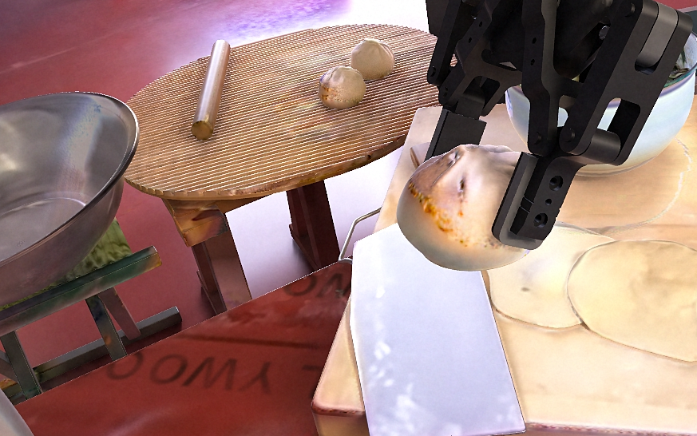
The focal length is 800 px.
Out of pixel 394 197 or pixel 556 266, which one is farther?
pixel 394 197

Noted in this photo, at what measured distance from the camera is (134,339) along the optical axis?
1231 millimetres

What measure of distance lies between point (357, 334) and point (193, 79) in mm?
759

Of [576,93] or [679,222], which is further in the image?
[679,222]

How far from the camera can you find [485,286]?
54.0cm

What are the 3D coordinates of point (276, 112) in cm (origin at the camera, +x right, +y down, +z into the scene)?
(-9.3, -13.6, 102.9)

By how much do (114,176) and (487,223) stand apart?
591 millimetres

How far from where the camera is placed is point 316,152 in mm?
924

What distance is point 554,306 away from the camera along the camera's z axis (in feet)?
1.685

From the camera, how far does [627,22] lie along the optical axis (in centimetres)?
27.4

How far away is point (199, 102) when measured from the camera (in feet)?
3.386

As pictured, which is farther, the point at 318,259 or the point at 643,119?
the point at 318,259

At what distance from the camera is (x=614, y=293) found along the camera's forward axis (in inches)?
20.07

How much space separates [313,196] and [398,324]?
2.201 feet

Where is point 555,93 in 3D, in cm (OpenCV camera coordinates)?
(8.0, -4.8, 30.6)

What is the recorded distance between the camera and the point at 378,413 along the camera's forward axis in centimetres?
46.5

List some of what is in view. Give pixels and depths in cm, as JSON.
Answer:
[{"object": "dough wrapper", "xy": [663, 296], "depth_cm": 50.4}, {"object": "cleaver", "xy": [413, 360], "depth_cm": 49.5}]

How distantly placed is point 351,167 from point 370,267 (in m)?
0.335
